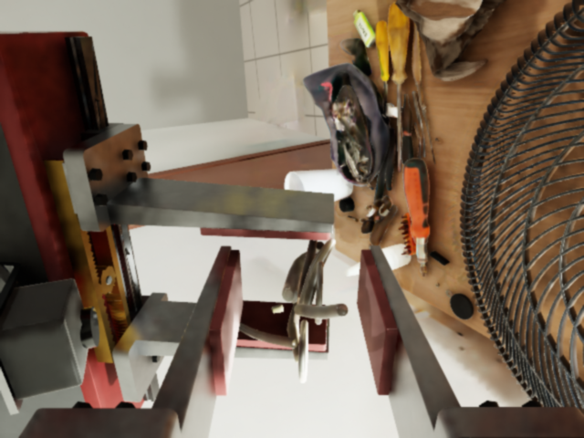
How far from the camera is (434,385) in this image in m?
0.087

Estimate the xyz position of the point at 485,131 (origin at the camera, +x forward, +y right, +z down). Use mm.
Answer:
(429, 202, -91)

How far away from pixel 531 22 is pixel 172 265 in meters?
0.795

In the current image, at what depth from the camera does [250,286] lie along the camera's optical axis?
84.5cm

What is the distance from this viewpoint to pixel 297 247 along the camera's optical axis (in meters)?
1.006

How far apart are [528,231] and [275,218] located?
0.349 m

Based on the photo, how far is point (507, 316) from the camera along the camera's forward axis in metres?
0.439

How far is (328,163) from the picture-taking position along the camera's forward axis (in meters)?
1.736

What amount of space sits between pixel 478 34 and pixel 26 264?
1.749ft

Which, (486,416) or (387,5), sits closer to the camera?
(486,416)

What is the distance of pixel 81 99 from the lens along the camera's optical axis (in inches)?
5.35

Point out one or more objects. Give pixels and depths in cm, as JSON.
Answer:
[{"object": "dark purple pouch", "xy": [320, 88], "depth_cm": 75.8}, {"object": "black fan", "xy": [542, 372], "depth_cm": 41.6}]

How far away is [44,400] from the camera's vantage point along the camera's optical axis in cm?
15.9

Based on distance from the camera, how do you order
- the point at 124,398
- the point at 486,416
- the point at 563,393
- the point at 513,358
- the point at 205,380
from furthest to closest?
the point at 513,358 > the point at 563,393 > the point at 124,398 > the point at 205,380 > the point at 486,416

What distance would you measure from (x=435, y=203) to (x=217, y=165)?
129.5 cm

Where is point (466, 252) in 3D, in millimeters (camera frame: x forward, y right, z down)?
(488, 206, 39)

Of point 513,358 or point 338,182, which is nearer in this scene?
point 513,358

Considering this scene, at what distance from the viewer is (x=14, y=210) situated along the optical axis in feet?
0.405
